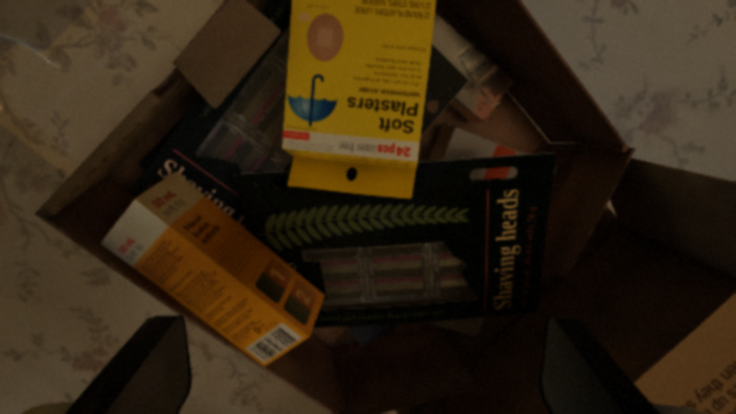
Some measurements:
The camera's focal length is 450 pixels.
Looking at the image, is the orange long carton at 180,232 situated on the gripper's left or right?
Left.

Give the two-axis move, ignoring depth, that centers the gripper on the yellow small carton at 335,79.
17 millimetres left / 59 millimetres up.

Should the hand be moved left or right to match up with point 495,122?
Right.

How far away is point 319,338 from the hand's fingertips?
317 millimetres.

